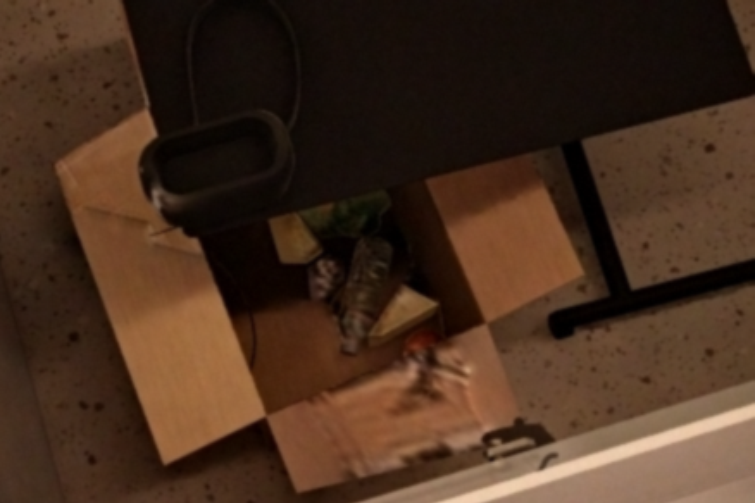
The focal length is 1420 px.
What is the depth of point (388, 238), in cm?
236.3
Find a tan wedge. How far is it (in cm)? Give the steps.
Position in the image: (293, 229)
Edges: (275, 244), (311, 233)
Size in the image = √((311 − 275)² + (244 − 233)²) = 38 px
Real size ≈ 6.2 cm
Depth = focal length × real size / size in the image = 1420 × 6.2 / 38 = 231.7 cm
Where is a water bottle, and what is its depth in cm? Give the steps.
Position in the image: (371, 248)
Edges: (348, 354), (377, 238)
Size in the image = √((377 − 348)² + (354 − 238)²) = 120 px
Real size ≈ 19.7 cm
Depth = focal length × real size / size in the image = 1420 × 19.7 / 120 = 233.1 cm
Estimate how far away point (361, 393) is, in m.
1.992
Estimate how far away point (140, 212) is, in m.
2.078
